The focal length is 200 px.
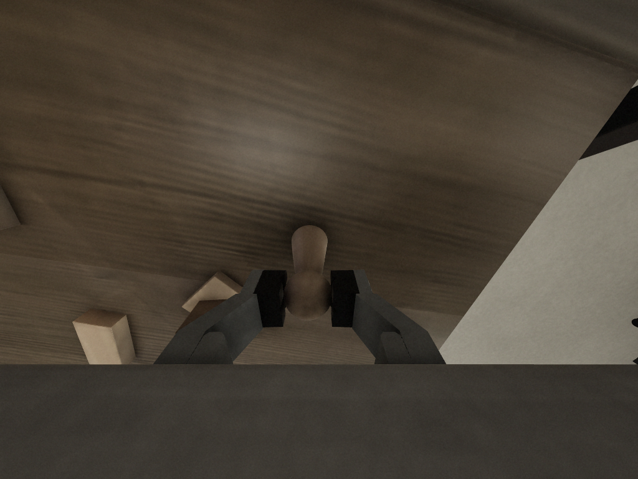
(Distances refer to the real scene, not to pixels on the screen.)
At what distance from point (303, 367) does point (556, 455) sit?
0.039m

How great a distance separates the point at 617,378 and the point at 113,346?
0.278 metres

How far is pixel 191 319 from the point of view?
13.7cm

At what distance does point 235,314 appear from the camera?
64 millimetres

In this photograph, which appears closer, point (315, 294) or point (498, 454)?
point (498, 454)

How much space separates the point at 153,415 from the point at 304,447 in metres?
0.025

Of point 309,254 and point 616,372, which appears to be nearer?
point 616,372

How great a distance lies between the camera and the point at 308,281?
3.02 inches

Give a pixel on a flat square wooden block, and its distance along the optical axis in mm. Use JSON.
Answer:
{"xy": [222, 282], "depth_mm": 147}

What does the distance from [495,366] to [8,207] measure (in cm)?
25.7

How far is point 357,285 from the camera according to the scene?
75 mm

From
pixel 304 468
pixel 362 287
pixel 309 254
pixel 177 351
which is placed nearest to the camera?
pixel 304 468

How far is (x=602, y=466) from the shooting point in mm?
27

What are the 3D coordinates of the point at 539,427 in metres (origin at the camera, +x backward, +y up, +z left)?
(-0.030, -0.029, -0.034)

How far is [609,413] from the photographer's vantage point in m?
0.032

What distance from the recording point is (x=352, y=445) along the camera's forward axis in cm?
2.9

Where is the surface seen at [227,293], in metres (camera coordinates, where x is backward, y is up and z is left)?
(-0.152, -0.042, 0.071)

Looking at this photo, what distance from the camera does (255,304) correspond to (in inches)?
2.80
